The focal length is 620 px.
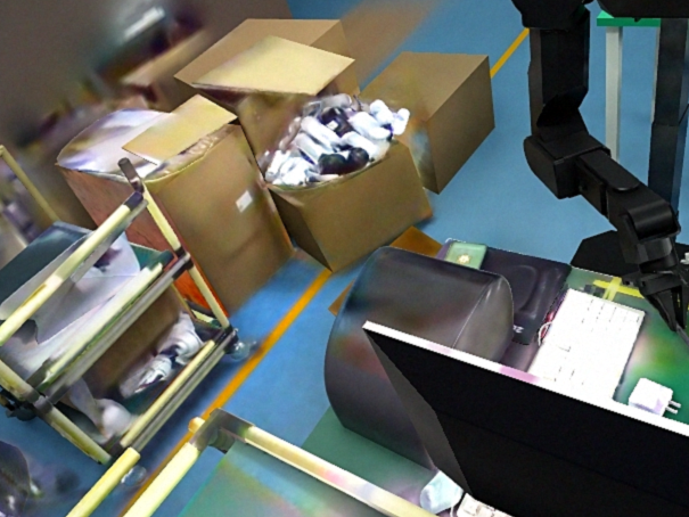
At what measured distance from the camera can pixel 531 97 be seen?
3.845 ft

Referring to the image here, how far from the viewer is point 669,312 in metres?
0.947

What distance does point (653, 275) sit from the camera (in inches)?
36.79

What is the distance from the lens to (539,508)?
673 millimetres

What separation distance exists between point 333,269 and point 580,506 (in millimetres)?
1799

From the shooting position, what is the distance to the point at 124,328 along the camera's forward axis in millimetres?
1744

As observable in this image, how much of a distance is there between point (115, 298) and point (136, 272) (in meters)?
0.116

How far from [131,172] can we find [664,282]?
4.278 feet

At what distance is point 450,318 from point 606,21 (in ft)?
4.278

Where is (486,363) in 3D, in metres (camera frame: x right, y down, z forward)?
(0.127, 0.094, 0.553)

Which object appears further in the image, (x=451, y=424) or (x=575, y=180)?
(x=575, y=180)

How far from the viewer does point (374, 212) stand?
2322 mm

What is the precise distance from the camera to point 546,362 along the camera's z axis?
981 millimetres

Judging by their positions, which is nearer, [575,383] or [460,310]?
[460,310]

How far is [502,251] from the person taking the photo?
1.208 metres

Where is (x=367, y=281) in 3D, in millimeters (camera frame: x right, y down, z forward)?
(36, 36, 966)

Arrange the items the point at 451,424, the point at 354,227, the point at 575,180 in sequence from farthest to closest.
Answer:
1. the point at 354,227
2. the point at 575,180
3. the point at 451,424
